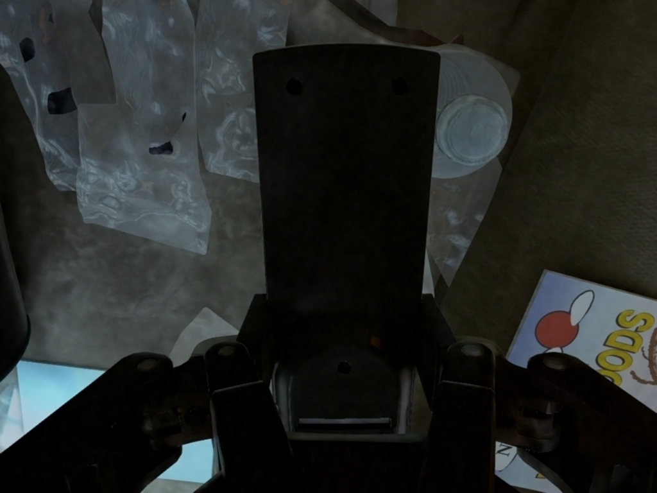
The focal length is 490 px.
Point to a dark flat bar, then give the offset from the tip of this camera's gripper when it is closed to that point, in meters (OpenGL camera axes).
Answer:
[342, 140], offset (-0.001, 0.053, 0.040)

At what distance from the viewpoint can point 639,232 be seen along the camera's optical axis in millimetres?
286

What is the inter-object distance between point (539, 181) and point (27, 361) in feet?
1.57

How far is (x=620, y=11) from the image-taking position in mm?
288

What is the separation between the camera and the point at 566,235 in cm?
31.2

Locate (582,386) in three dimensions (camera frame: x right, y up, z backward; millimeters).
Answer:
(56, -31, -108)

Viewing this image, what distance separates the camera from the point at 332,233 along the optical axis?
0.14m

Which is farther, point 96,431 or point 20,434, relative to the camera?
point 20,434

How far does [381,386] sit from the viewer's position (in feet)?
0.51

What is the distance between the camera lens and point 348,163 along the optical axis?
5.27 inches

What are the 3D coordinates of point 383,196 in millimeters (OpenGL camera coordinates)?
(16, 14, -138)

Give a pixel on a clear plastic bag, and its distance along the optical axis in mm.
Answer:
(134, 170), 350 mm

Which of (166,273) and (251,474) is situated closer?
(251,474)

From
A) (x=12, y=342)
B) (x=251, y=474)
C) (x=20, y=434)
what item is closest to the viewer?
(x=251, y=474)

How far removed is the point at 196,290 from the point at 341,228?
0.33 metres

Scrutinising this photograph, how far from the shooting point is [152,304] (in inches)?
17.69

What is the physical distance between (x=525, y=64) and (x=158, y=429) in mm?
798

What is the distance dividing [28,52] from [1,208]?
0.520 feet

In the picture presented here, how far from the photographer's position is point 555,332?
0.29 m
